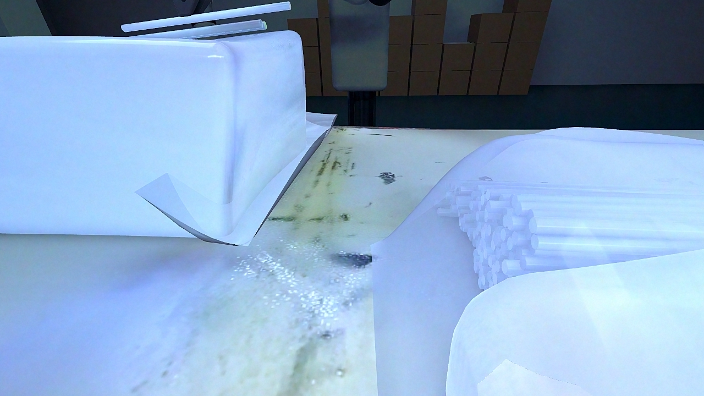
Question: Let me know the depth of the white rectangular block @ [230, 127]. Roughly is fine. Reply in plain English.
Answer: The distance from the camera to the white rectangular block @ [230, 127] is 0.21 meters.

Question: Let me know the depth of the glue stick @ [280, 6]. Roughly is fine. Reply in plain English.
Answer: The distance from the camera to the glue stick @ [280, 6] is 0.32 meters.

Question: Let me know the depth of the spot at [110, 169]. Roughly is fine. Reply in plain English.
Answer: The distance from the camera to the spot at [110, 169] is 0.23 meters.

Question: Let me know the depth of the spot at [14, 46]. Roughly is fine. Reply in plain English.
Answer: The distance from the camera to the spot at [14, 46] is 0.19 meters.

Question: Let me know the depth of the spot at [231, 32]. Roughly is fine. Reply in plain English.
Answer: The distance from the camera to the spot at [231, 32] is 0.33 meters.

Question: Let me know the depth of the spot at [150, 163]. Roughly is fine. Reply in plain English.
Answer: The distance from the camera to the spot at [150, 163] is 0.22 meters.

Question: Camera distance of the spot at [215, 191]? Roughly is fine. Reply in plain English.
Answer: The camera's distance to the spot at [215, 191] comes out to 0.23 meters.

